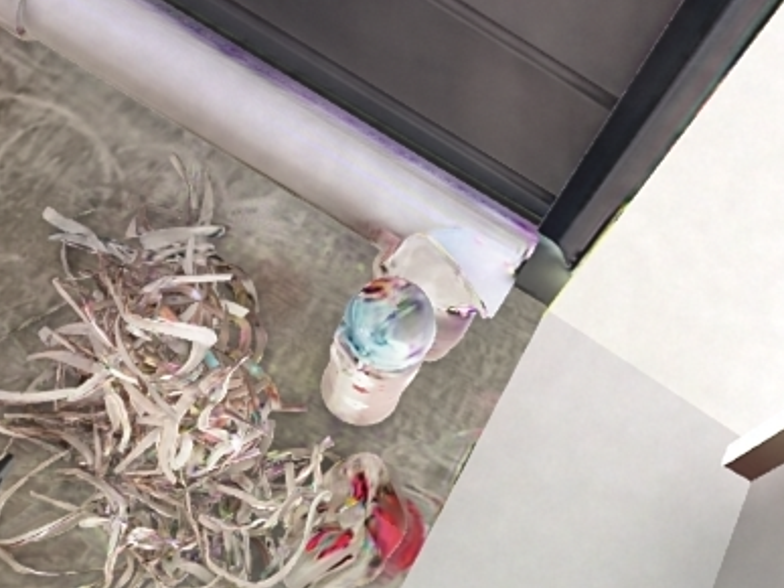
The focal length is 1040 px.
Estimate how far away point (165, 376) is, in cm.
76.1
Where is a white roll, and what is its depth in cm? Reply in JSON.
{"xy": [315, 142], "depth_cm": 95.5}
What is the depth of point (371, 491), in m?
0.913
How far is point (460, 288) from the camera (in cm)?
92.4
